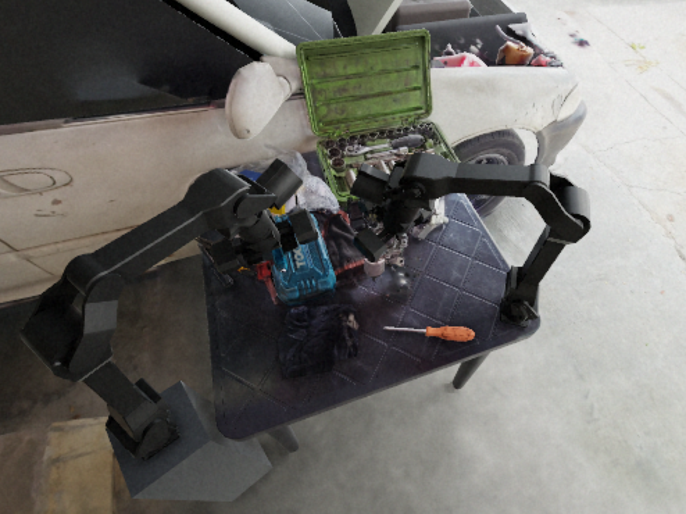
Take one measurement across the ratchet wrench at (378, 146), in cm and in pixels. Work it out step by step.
Actual size ≈ 25.4 cm
Edges: (346, 152), (424, 139)
Size in pixels = √((424 − 346)² + (152 − 139)²) = 79 px
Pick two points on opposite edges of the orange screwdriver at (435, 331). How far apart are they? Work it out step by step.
Actual size ≈ 19.3 cm
Edges: (388, 327), (474, 335)
Size in pixels = √((474 − 388)² + (335 − 327)²) = 86 px
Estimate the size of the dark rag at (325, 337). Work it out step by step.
Actual size ≈ 17.0 cm
Edges: (277, 344), (356, 333)
Size in pixels = √((356 − 277)² + (344 − 333)²) = 80 px
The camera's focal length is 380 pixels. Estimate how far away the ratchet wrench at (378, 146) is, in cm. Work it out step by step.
Distance = focal length × actual size ÷ size in pixels = 380 × 25.4 ÷ 79 = 122.2 cm
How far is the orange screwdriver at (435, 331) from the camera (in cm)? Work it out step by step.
Distance = focal length × actual size ÷ size in pixels = 380 × 19.3 ÷ 86 = 85.3 cm
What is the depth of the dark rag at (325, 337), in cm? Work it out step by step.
Distance = focal length × actual size ÷ size in pixels = 380 × 17.0 ÷ 80 = 80.8 cm
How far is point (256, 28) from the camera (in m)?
0.969
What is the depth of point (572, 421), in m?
1.416
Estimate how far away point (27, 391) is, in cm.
132.1
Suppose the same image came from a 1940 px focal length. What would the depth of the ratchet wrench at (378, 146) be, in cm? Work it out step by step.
Distance = focal length × actual size ÷ size in pixels = 1940 × 25.4 ÷ 79 = 623.7 cm
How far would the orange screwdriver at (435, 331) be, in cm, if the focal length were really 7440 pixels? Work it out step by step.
Distance = focal length × actual size ÷ size in pixels = 7440 × 19.3 ÷ 86 = 1669.7 cm
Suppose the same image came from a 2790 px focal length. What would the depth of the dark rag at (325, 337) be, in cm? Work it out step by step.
Distance = focal length × actual size ÷ size in pixels = 2790 × 17.0 ÷ 80 = 592.9 cm
